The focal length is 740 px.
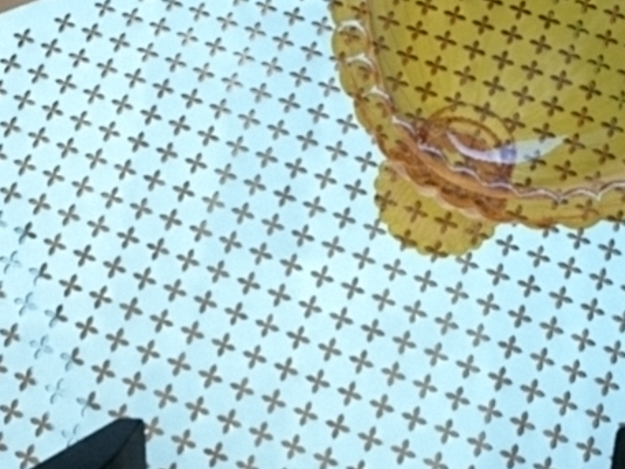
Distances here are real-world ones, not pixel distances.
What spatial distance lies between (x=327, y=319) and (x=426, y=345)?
28 mm

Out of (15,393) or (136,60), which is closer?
(15,393)

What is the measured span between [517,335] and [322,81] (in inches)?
3.68

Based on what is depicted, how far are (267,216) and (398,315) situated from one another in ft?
0.15

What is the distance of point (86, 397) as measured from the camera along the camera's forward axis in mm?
196

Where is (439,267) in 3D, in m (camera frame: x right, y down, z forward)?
(0.036, 0.009, 0.208)

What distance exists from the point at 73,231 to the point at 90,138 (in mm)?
28

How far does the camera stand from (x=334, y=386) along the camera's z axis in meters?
0.20

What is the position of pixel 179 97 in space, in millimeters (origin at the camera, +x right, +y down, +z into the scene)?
(-39, -41, 220)

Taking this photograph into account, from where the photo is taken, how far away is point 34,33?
0.738 ft

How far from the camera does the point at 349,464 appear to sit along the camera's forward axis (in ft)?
0.63

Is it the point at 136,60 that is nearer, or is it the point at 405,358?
the point at 405,358

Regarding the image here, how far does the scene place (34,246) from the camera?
0.678 feet

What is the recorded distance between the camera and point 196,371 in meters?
0.20

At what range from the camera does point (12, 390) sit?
196mm

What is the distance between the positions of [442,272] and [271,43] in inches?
3.41

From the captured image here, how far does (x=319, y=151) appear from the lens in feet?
0.71

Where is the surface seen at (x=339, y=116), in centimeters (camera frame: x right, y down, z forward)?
(0.8, -3.5, 22.0)

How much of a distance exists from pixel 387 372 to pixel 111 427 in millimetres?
247

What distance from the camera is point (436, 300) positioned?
0.674ft

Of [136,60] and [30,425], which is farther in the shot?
[136,60]
